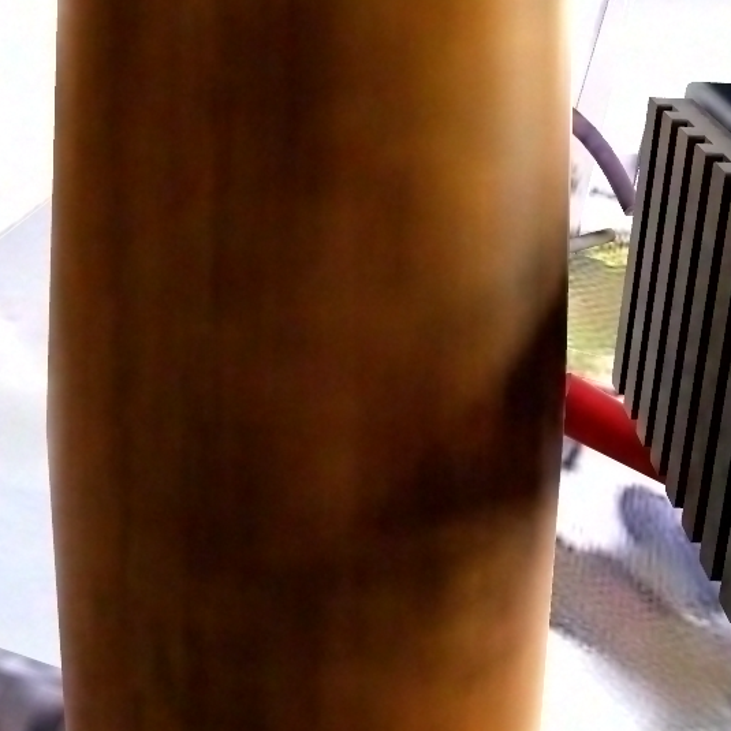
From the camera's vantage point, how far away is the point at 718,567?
8.3 cm

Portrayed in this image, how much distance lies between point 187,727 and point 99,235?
29 mm

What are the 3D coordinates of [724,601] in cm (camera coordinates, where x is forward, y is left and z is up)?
(8.1, -2.0, -1.3)

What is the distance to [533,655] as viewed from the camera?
3.63 inches

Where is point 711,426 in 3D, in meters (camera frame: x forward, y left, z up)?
(0.084, -0.020, -0.003)

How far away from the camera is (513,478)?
0.084 meters

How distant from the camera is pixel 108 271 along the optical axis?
0.075 metres

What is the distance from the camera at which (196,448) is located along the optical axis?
7.6cm

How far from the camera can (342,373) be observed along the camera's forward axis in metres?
0.075

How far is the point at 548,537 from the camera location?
0.091 m

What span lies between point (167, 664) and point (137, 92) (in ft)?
0.106

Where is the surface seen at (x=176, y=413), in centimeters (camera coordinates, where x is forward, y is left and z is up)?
(7.6, 1.0, -0.3)

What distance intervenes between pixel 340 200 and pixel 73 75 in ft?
0.053

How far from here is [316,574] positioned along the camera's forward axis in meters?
0.079

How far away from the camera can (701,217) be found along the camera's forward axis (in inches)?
3.46
